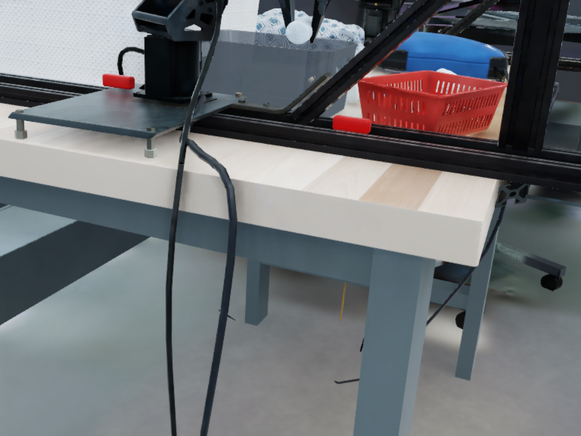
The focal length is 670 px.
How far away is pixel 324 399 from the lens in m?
1.660

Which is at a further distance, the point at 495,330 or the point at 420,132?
the point at 495,330

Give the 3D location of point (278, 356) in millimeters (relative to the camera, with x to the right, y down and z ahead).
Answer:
(-32, 378, 1833)

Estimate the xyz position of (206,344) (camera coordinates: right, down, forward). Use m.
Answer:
(-0.235, 0.352, 1.870)

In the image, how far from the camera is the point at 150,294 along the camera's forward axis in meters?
2.127

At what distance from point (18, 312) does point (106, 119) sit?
58.3cm

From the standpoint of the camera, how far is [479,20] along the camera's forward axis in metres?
1.749

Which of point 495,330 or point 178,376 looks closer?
point 178,376

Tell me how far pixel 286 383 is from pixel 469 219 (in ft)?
4.260

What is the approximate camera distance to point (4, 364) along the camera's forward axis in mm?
1724

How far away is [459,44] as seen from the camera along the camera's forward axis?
1182 mm

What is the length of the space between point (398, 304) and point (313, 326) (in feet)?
4.826

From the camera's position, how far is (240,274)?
2.303m

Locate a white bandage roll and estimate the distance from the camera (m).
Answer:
[303,33], 0.765 m

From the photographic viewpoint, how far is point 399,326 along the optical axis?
1.810ft

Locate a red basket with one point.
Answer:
(491, 97)

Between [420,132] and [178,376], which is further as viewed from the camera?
[178,376]

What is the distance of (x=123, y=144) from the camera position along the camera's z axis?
0.632 metres

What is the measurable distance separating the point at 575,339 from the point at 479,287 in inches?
21.09
